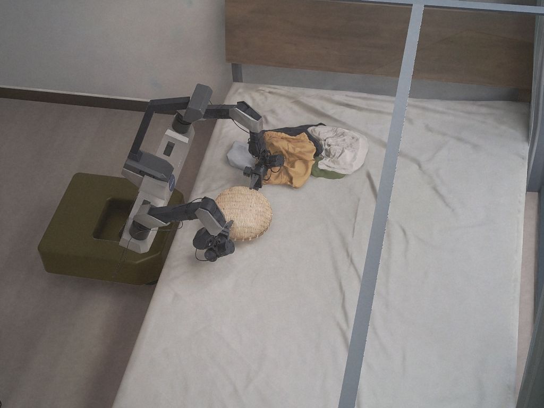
<question>How far is the woven basket at (x=257, y=215) to the olive green garment at (x=317, y=171)?</question>
<answer>0.46 m</answer>
<question>I need to know if the point at (x=104, y=370) is closer than 7 m to the camera. (yes/no)</question>
<answer>Yes</answer>
<question>how far between the point at (x=105, y=9) and the white crumpled garment at (x=352, y=150)</question>
<answer>1.53 m</answer>
<question>What's the length of the vector from the point at (x=209, y=88) to the point at (x=91, y=315)?</question>
<answer>1.26 m</answer>
